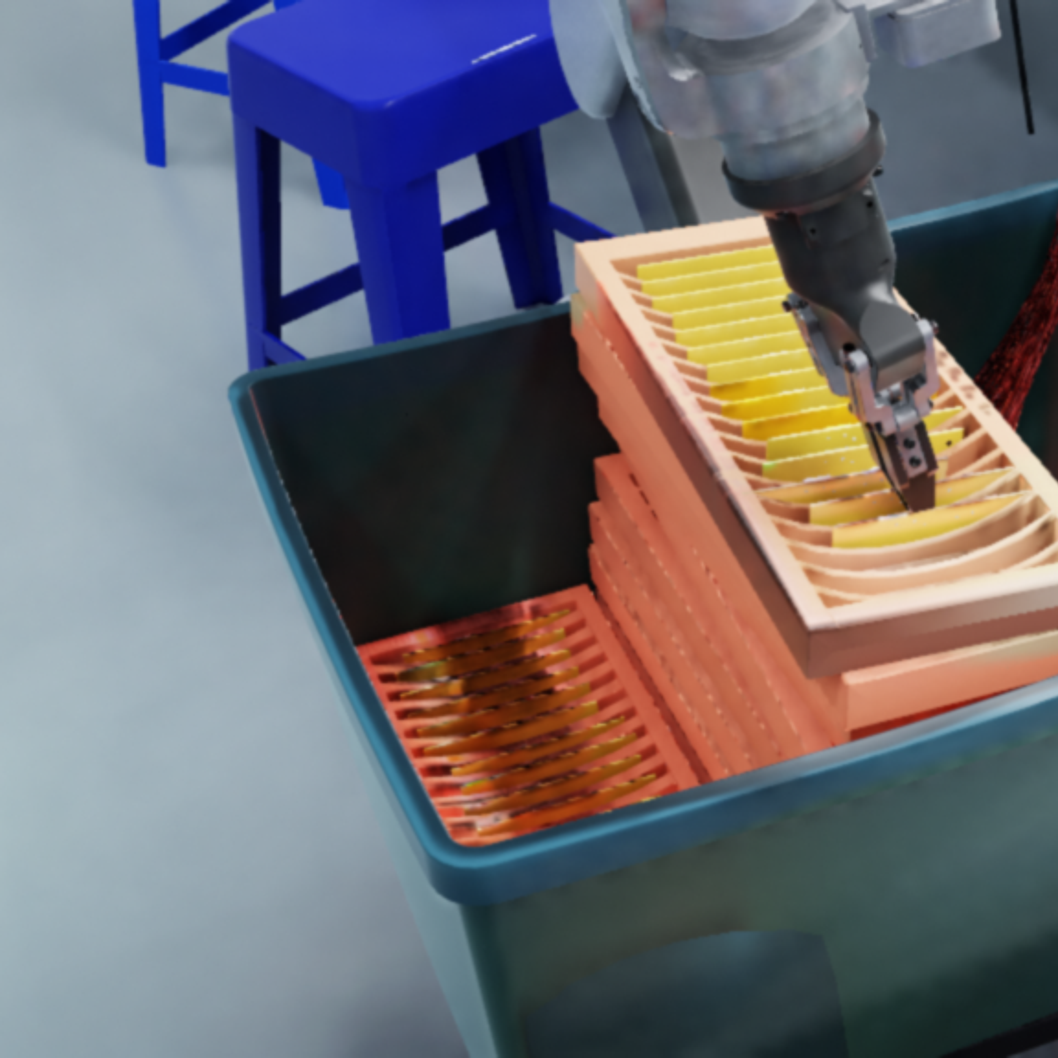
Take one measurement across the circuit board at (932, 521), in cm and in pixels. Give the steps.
Physical size ≈ 8.5 cm
Endpoints: (832, 541), (1002, 508)
Apparent size = √((1002 - 832)² + (541 - 508)²) = 173 px
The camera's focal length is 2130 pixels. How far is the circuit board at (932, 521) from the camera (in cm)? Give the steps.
Distance = focal length × physical size / apparent size = 2130 × 8.5 / 173 = 104.7 cm
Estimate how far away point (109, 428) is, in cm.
232.6
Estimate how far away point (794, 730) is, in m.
1.020
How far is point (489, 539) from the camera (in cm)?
127.4
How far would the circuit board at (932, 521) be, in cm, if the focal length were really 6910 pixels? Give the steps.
Distance = focal length × physical size / apparent size = 6910 × 8.5 / 173 = 339.5 cm
